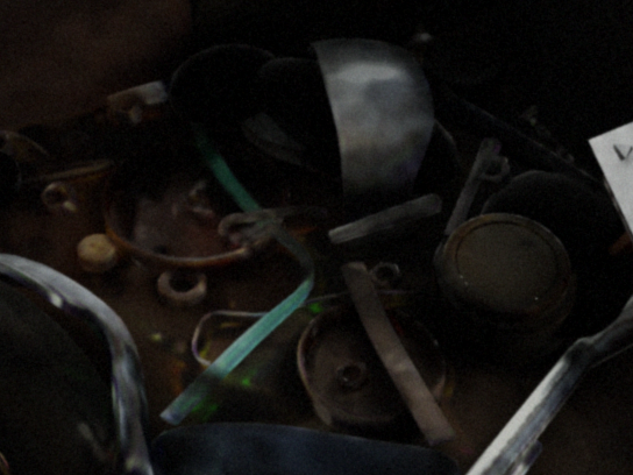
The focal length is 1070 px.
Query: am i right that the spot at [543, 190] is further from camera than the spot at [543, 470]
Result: Yes.
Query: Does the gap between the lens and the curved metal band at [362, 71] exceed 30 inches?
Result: No.
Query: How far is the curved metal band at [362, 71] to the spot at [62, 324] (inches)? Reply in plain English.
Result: Approximately 4.8 inches.
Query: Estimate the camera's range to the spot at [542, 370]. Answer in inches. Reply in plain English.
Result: Roughly 12.5 inches from the viewpoint.
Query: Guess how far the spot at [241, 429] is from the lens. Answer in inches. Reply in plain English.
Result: About 11.3 inches from the camera.
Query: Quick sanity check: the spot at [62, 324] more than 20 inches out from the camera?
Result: No.
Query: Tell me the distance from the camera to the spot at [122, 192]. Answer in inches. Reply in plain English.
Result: I'd estimate 14.2 inches.
